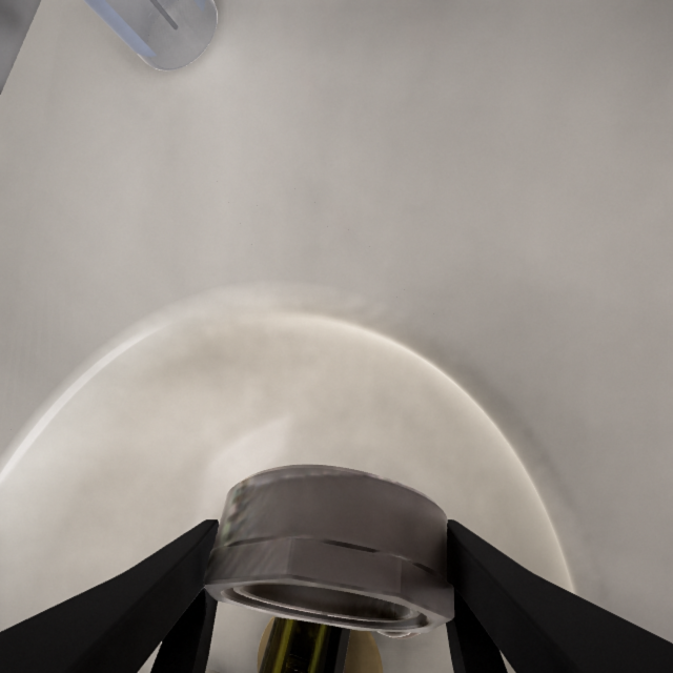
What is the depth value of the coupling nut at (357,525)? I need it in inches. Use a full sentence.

Relative to the camera, the coupling nut at (357,525) sits at a depth of 3.8 inches.

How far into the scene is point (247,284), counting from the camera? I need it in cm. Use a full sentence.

The camera sees point (247,284) at a depth of 17.0 centimeters.

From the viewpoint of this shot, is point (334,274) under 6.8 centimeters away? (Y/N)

N

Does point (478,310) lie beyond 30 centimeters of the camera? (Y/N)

N

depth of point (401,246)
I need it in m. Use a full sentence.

From the lens, point (401,246) is about 0.155 meters away.

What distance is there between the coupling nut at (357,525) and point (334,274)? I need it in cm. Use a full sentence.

The vector from the coupling nut at (357,525) to point (334,274) has a length of 8.2 centimeters.

